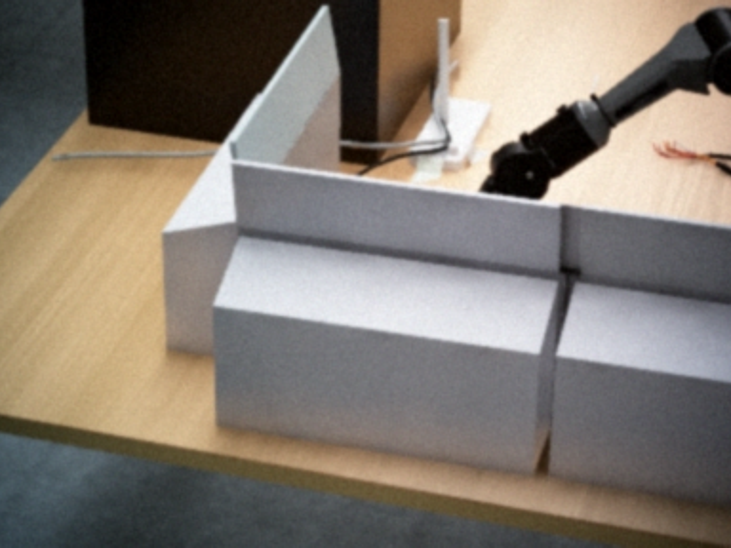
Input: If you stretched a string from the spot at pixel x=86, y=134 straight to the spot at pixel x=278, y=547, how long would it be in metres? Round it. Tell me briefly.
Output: I get 0.8 m.
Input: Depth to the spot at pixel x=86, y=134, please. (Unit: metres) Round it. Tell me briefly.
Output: About 3.2 m.
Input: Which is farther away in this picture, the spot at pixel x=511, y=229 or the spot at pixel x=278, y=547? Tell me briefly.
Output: The spot at pixel x=278, y=547, by depth.
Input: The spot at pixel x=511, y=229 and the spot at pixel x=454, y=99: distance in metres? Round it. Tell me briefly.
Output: Close to 0.8 m.
